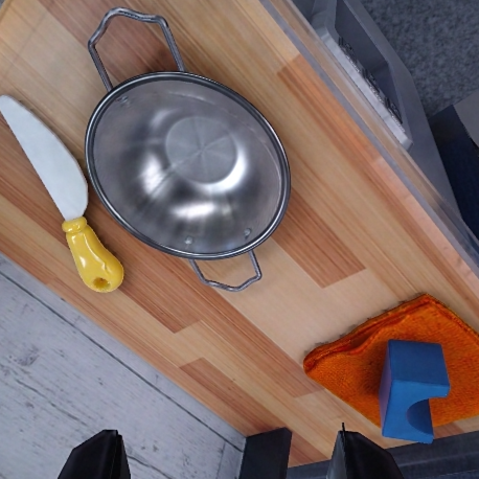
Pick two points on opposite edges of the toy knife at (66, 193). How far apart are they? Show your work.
Real span ≈ 12.0 cm
Endpoints: (23, 104), (113, 289)
Apparent span = sqrt((113 - 23)^2 + (289 - 104)^2) = 206 px
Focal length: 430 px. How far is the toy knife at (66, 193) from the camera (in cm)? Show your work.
Distance from the camera = focal length * real span / apparent span = 430 * 12.0 / 206 = 25.0 cm
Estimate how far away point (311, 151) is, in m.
0.208
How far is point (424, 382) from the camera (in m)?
0.232
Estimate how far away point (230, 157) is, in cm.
21.8
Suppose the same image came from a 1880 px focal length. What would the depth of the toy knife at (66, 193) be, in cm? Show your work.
Distance from the camera = focal length * real span / apparent span = 1880 * 12.0 / 206 = 109.5 cm
